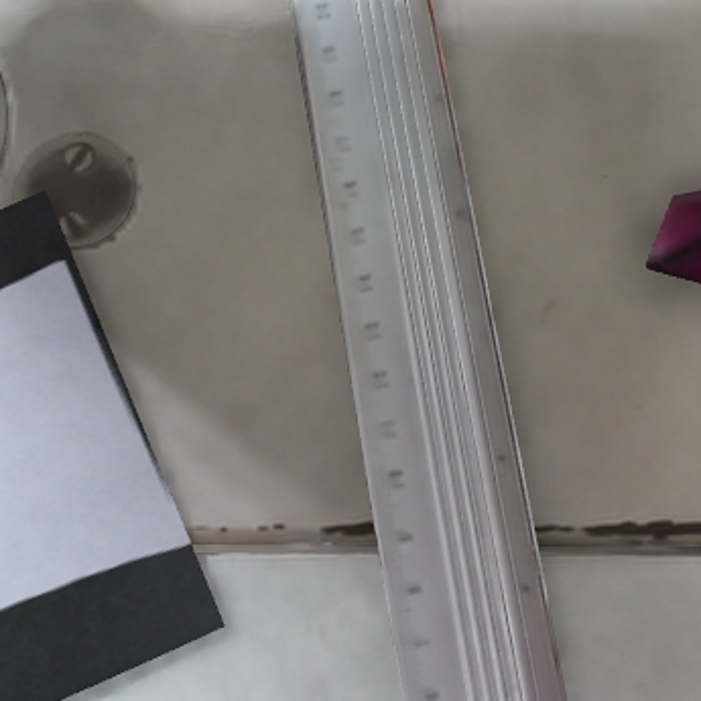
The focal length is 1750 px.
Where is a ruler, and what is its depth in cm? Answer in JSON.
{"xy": [380, 252], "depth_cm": 34.7}
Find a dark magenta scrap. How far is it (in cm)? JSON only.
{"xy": [699, 224], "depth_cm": 34.4}
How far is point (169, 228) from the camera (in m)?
0.35
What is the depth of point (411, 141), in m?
0.35
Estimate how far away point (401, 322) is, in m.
0.34
